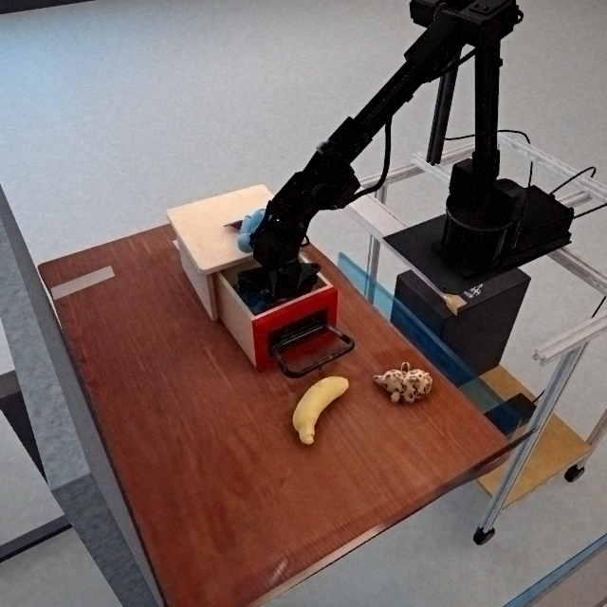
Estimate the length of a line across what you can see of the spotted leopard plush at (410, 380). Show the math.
Real size ≈ 5.2 cm
Edges: (389, 391), (428, 373)
Size in the image = √((428 - 389)² + (391 - 373)²) = 43 px
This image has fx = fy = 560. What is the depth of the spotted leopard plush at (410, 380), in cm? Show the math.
Distance = focal length · real size / size in the image = 560 · 5.2 / 43 = 67.7 cm
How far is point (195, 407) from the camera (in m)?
0.666
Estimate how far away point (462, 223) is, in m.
0.775
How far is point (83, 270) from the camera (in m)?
0.847
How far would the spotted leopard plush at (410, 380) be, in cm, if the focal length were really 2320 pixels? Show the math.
Distance = focal length · real size / size in the image = 2320 · 5.2 / 43 = 280.6 cm
